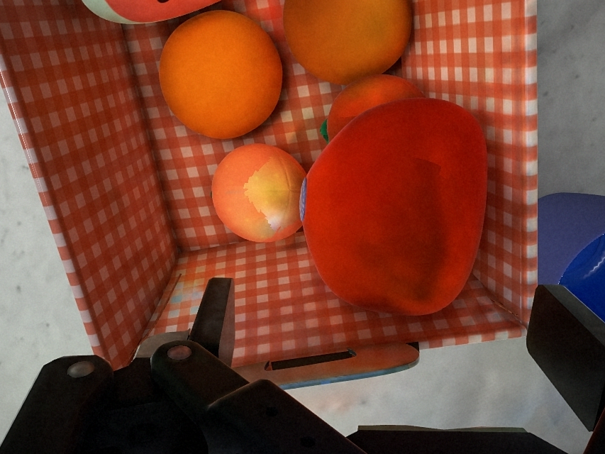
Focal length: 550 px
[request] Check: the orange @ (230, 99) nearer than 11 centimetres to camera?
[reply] No.
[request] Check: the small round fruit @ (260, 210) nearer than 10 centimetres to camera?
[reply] No.
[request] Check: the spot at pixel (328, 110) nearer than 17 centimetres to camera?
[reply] No.
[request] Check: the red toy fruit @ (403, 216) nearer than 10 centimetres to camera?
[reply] No.
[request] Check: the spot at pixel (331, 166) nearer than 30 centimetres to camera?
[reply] Yes.
